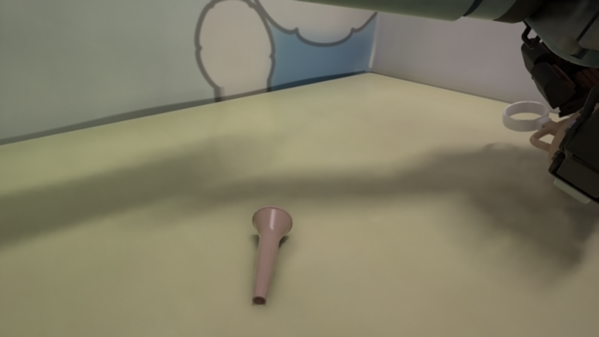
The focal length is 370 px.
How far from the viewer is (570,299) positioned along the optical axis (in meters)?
0.168

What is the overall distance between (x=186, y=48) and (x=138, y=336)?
1.152 feet

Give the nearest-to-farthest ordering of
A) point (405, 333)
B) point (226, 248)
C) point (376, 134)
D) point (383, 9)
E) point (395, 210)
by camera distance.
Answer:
1. point (405, 333)
2. point (383, 9)
3. point (226, 248)
4. point (395, 210)
5. point (376, 134)

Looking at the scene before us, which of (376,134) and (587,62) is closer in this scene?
(587,62)

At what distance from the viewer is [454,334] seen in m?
0.153

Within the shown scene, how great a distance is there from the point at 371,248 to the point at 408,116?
0.238 meters

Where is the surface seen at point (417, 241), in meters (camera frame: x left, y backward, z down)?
(-0.067, -0.208, 0.041)

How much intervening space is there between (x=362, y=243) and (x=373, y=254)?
0.010 metres

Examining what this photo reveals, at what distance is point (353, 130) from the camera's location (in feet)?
1.207

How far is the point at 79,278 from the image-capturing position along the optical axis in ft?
0.613

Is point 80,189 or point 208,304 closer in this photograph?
point 208,304

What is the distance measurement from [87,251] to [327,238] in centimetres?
13.5

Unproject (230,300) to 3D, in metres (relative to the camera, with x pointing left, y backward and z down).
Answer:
(0.032, -0.172, 0.061)

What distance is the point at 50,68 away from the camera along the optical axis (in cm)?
36.1

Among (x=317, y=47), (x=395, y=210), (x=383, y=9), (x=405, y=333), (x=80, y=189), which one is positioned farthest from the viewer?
(x=317, y=47)

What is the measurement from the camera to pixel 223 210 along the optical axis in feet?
0.792

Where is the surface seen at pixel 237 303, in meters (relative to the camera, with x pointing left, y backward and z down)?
(0.029, -0.170, 0.062)

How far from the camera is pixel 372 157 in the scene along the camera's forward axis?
31.0 cm

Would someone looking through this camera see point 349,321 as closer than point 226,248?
Yes

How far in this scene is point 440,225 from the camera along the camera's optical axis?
0.221 metres

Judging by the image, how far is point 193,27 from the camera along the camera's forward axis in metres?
0.426

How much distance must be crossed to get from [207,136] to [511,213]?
0.265 m

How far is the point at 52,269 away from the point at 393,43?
517 millimetres
